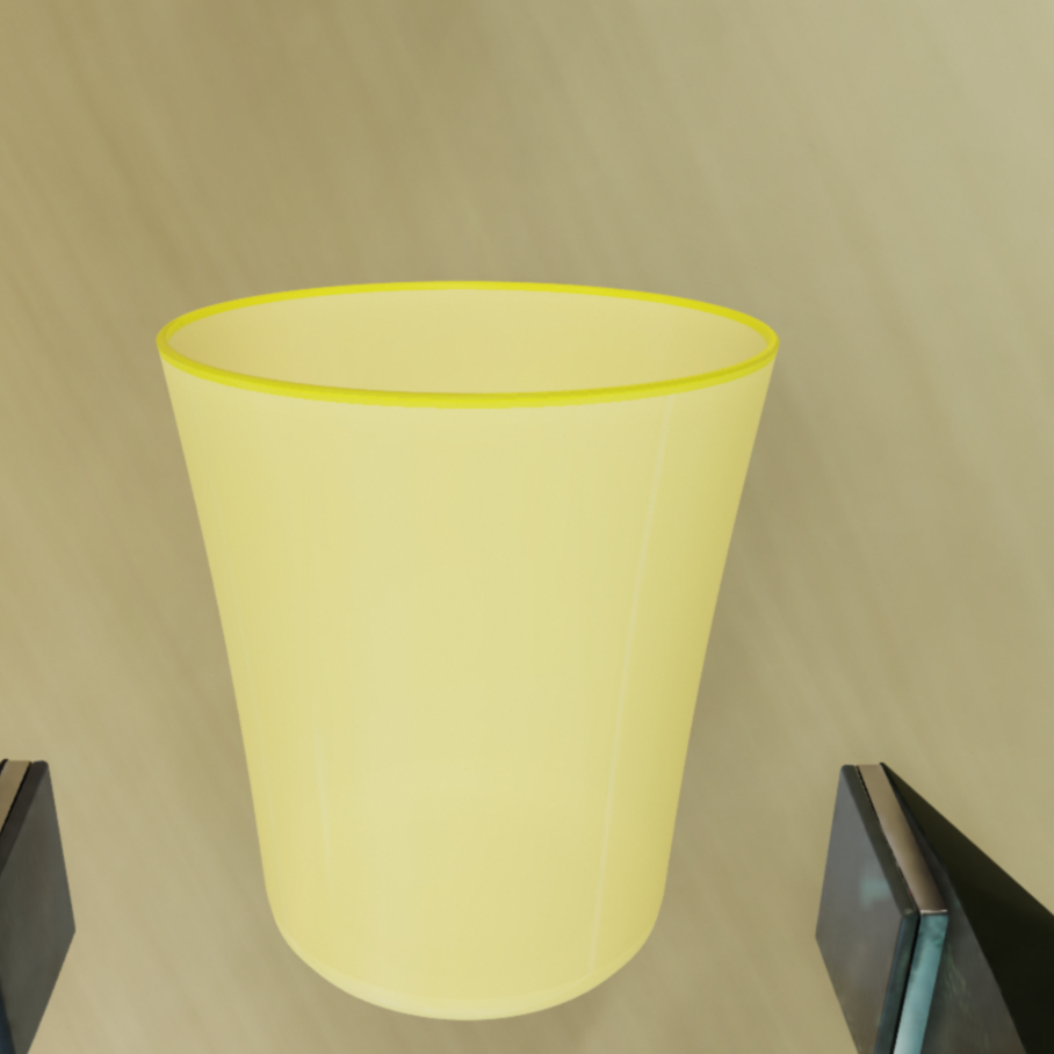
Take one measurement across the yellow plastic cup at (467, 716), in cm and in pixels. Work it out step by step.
Physical span ≈ 10.4 cm
Edges: (467, 280), (467, 1020)
Apparent span = 1020 - 280 = 740 px
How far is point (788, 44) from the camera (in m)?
0.182
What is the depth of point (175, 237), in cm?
20.7
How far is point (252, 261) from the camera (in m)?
0.205
